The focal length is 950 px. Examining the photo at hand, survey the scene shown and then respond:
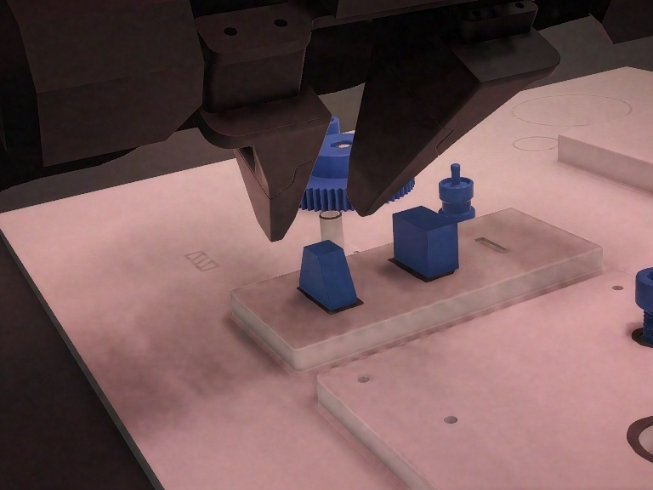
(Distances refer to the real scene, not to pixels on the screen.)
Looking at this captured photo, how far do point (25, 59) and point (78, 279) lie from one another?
0.621ft

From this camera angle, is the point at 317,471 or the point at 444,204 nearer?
the point at 317,471

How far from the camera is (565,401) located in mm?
235

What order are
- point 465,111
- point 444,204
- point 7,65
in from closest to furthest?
point 7,65, point 465,111, point 444,204

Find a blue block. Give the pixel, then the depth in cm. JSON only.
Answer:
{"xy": [416, 246], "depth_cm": 30.9}

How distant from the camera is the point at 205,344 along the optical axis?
297mm

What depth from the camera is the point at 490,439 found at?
223mm

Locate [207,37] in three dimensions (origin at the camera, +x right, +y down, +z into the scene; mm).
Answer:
(-25, -44, 200)

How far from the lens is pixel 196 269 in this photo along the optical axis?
352mm

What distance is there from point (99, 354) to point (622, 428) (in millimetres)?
160

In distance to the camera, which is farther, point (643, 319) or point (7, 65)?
point (643, 319)

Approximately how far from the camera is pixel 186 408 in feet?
0.86

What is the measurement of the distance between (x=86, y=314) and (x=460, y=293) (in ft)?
0.42

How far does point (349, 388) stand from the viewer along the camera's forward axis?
0.25 metres

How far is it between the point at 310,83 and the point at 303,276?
920mm

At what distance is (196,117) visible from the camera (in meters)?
0.21

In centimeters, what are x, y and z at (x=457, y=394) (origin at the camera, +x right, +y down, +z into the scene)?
(3.4, 3.8, 24.2)

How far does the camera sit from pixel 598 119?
1.591ft
